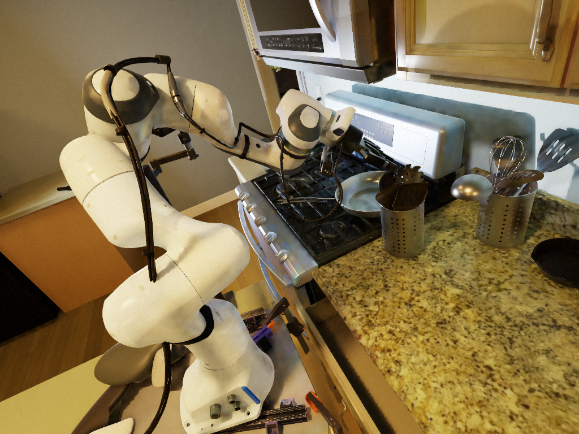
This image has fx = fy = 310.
does the camera sit more than 2200 mm from the stove grate at pixel (x=333, y=226)
Return JSON. Answer: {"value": false}
Taking depth into account, what's the distance between the stove grate at pixel (x=333, y=226) and the silver utensil holder at pixel (x=415, y=236)? (Unit: mm) Return JSON. Answer: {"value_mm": 296}
Is pixel (x=305, y=144) less than 1000 mm away from where the picture was taken? Return JSON. Answer: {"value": true}
If you stretched a string from the slotted turner at pixel (x=566, y=137) straight to the dark brown slotted spatula at pixel (x=420, y=187), how long would it be? (Unit: mm) Return JSON. Answer: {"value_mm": 360}
pixel (x=362, y=92) vs the slotted turner at pixel (x=566, y=137), which is further away
Return JSON. Answer: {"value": "pixel (x=362, y=92)"}
Work out how far pixel (x=362, y=92) is from the dark spaghetti fork at pixel (x=410, y=172). (Unit: mm) Return JSON. Answer: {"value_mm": 746}
Is the dark brown slotted spatula at pixel (x=420, y=187) more remote from the camera than pixel (x=506, y=126)? Return JSON. Answer: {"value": false}
